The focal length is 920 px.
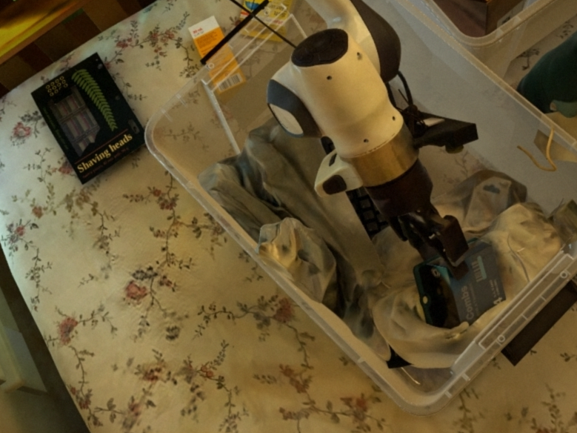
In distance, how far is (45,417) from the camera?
170.8 centimetres

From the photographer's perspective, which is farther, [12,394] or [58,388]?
[58,388]

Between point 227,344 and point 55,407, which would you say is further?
point 55,407

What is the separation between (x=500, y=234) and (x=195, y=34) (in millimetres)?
616

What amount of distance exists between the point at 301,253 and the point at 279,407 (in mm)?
285

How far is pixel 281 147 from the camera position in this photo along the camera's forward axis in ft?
4.263

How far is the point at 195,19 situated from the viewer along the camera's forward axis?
1561 mm

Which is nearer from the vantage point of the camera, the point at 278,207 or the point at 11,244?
the point at 278,207

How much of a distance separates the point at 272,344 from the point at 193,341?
119 mm

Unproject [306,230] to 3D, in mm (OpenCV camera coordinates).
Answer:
(22, 18, 1133)

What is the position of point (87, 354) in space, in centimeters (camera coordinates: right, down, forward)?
(-30.3, 20.7, 139.6)

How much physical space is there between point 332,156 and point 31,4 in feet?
2.195

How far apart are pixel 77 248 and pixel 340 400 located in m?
0.481

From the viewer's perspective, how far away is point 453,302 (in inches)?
46.34

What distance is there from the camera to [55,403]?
179.1 cm

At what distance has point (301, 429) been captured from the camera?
51.32 inches

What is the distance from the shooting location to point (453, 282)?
45.99 inches

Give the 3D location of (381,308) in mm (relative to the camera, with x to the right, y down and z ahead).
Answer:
(125, 123, 1233)

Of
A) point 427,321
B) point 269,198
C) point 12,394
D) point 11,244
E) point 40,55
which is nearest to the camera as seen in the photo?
point 427,321

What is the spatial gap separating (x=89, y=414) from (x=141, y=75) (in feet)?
1.826

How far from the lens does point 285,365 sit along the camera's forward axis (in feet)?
4.406

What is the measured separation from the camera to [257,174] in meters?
1.318

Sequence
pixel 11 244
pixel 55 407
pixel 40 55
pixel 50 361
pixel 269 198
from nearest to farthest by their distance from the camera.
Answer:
pixel 269 198 < pixel 11 244 < pixel 55 407 < pixel 50 361 < pixel 40 55
